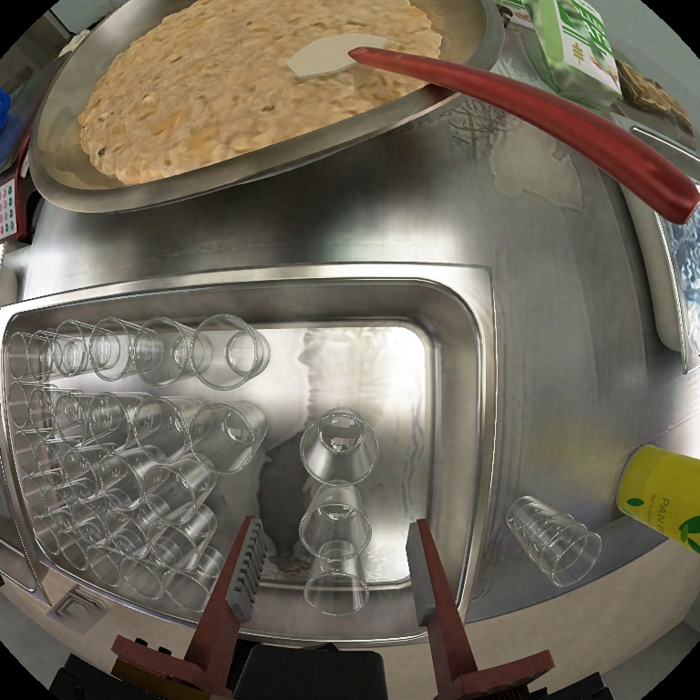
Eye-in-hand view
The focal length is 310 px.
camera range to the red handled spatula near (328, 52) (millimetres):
167
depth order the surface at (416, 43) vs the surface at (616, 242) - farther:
surface at (616, 242)
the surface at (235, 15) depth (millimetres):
178
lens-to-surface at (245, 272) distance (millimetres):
197
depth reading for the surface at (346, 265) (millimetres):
197
